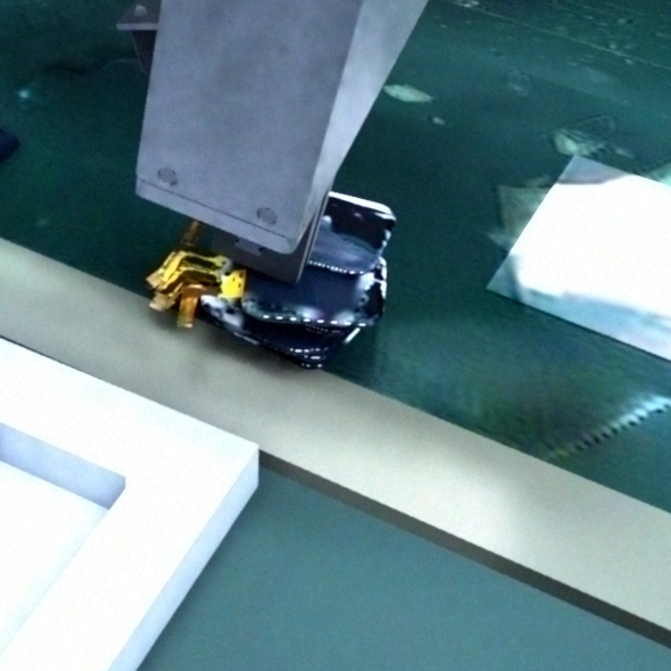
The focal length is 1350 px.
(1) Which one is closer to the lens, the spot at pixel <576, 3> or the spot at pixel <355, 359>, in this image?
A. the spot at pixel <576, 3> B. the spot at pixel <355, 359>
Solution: B
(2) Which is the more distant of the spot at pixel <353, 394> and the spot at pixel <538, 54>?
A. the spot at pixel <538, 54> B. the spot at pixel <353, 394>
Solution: A
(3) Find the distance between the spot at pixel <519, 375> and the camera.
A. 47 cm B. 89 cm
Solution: A
